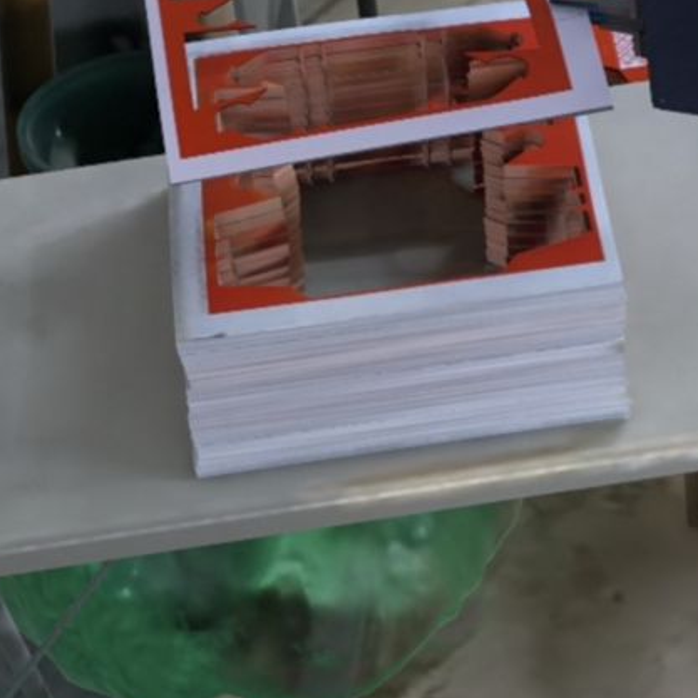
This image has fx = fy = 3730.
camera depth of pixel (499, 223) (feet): 11
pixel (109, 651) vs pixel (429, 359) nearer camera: pixel (429, 359)
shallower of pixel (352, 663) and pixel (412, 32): pixel (412, 32)
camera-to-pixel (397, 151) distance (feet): 12
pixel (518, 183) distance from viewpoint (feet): 11
